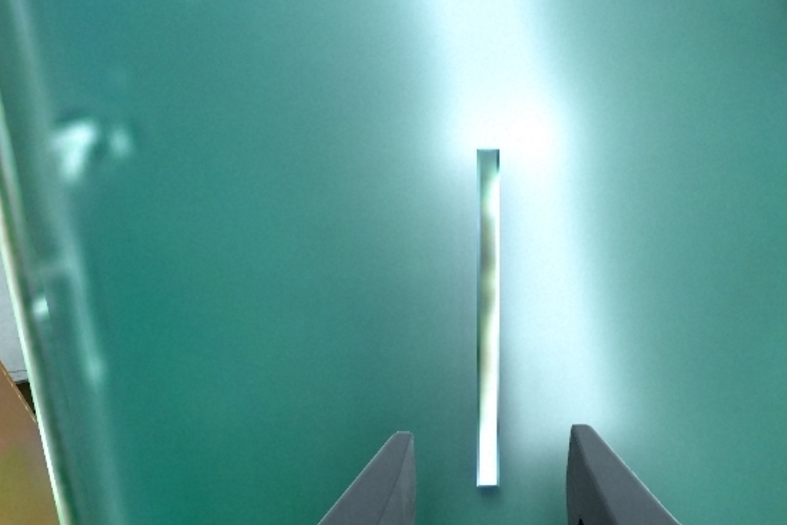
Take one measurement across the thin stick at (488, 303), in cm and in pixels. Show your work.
Physical size: about 7.7 cm
Opposite edges: (488, 148), (488, 486)
Apparent size = 486 - 148 = 338 px
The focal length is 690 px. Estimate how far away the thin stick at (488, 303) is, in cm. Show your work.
Distance from the camera = focal length * physical size / apparent size = 690 * 7.7 / 338 = 15.7 cm
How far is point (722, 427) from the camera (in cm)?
16.3
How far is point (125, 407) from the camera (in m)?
0.162
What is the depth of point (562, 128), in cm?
16.1
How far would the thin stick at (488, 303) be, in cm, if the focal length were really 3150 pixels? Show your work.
Distance from the camera = focal length * physical size / apparent size = 3150 * 7.7 / 338 = 71.8 cm
